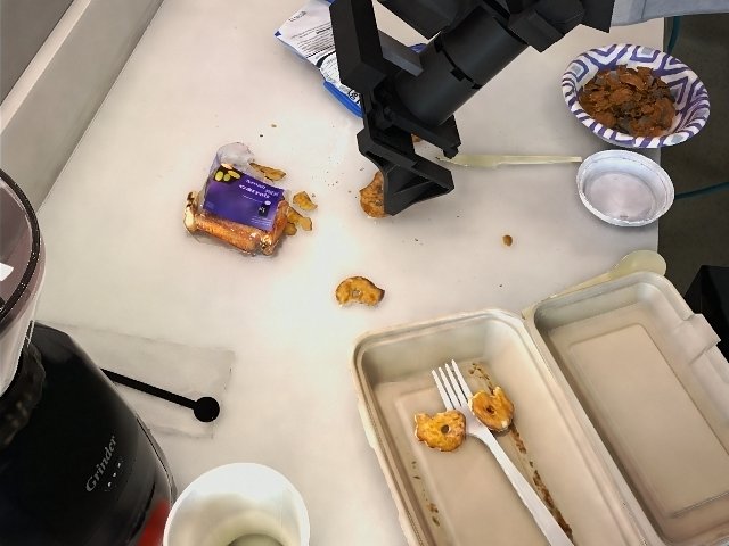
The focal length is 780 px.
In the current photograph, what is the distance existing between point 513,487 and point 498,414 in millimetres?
59

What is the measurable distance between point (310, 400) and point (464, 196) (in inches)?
10.49

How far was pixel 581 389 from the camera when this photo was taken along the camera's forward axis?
0.657 meters

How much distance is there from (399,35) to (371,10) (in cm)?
29.9

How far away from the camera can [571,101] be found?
0.807 m

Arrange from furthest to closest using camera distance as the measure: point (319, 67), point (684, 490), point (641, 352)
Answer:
point (319, 67)
point (641, 352)
point (684, 490)

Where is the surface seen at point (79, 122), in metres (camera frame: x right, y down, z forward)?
(-0.293, -0.155, 0.805)

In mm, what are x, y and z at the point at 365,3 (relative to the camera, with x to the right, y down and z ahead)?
(0, -215, 626)

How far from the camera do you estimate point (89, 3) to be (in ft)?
2.553

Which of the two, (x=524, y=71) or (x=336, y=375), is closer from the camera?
(x=336, y=375)

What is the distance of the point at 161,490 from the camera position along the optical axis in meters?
0.519

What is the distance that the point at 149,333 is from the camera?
688 mm

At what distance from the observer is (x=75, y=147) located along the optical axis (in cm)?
80.8

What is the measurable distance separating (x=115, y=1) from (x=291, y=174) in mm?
268

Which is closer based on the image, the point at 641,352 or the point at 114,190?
the point at 641,352

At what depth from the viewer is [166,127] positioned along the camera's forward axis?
2.712 feet

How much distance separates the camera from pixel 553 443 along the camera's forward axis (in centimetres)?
61.8
